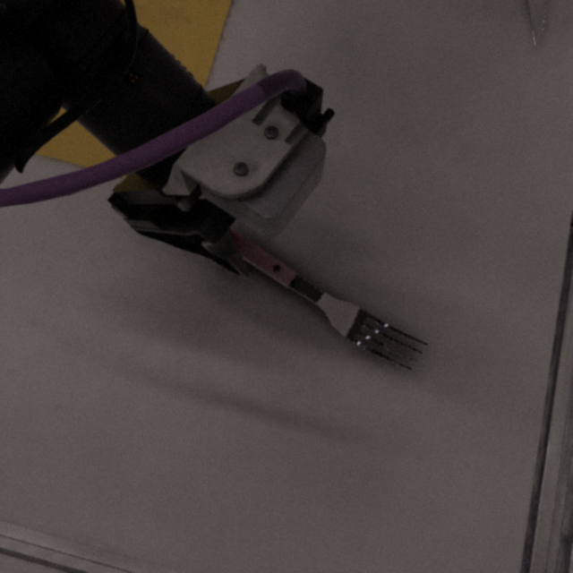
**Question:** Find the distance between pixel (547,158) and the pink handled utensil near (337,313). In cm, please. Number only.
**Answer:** 20

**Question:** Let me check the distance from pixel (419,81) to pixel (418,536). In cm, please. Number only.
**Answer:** 33

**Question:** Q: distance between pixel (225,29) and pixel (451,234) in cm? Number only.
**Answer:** 24

